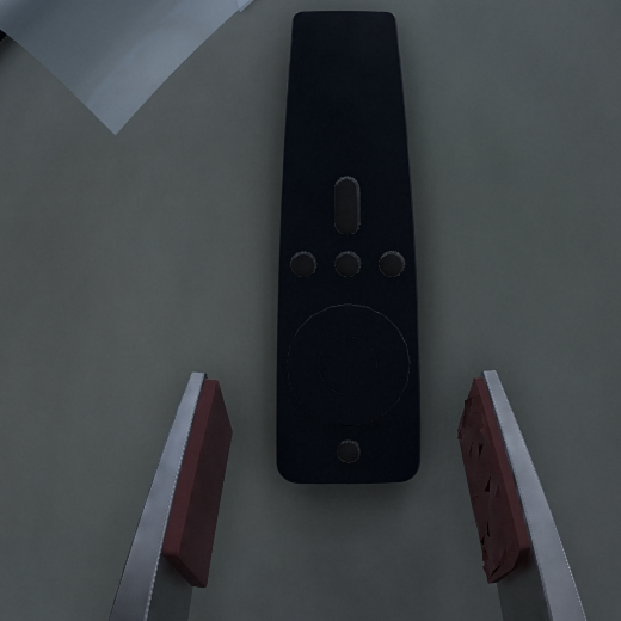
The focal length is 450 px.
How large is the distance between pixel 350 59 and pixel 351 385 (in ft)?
0.33

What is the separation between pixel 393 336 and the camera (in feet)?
0.37

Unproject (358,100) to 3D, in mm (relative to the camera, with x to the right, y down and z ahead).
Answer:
(14, -62, 123)

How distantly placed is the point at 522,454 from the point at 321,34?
5.32 inches

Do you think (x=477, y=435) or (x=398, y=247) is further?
(x=398, y=247)

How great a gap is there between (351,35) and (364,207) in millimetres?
63

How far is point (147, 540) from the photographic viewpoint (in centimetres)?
6.9

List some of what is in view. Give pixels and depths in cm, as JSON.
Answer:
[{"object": "black remote control", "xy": [370, 412], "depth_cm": 10.9}]

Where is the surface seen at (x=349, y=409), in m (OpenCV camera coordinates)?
(0.009, 0.025, 0.110)

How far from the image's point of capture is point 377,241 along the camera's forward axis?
0.383 ft

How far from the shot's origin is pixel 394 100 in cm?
12.3

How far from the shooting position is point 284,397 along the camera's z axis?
11.2 centimetres

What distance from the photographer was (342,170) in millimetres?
120

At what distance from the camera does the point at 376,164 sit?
4.72 inches

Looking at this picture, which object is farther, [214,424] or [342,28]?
[342,28]

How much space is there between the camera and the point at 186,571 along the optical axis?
2.87 inches

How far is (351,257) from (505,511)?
0.234ft
